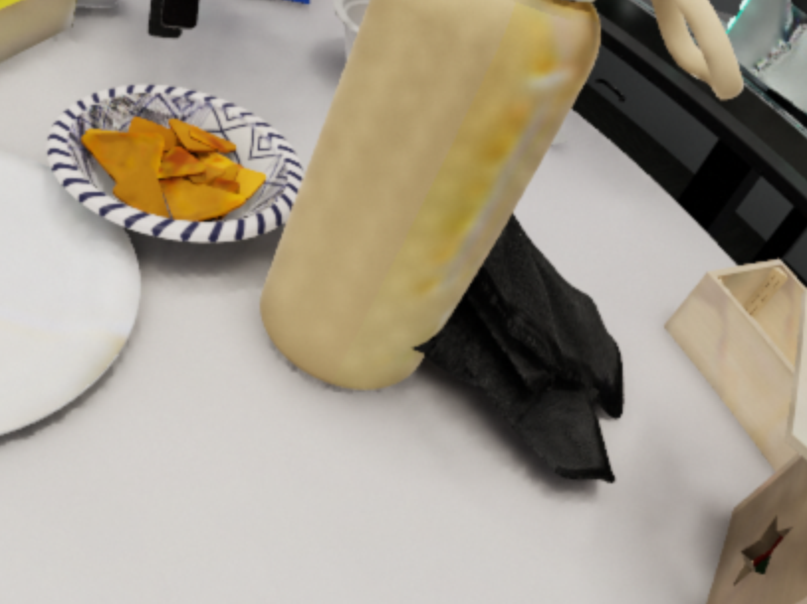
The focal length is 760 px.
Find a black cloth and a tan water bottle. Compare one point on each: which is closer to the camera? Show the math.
Black cloth: pixel (492, 347), depth ≈ 36.6 cm
Tan water bottle: pixel (367, 197), depth ≈ 29.1 cm
Comparison: 29.1 < 36.6
Closer to the camera: tan water bottle
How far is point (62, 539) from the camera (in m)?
0.273
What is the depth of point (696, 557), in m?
0.360
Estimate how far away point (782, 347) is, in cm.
52.6
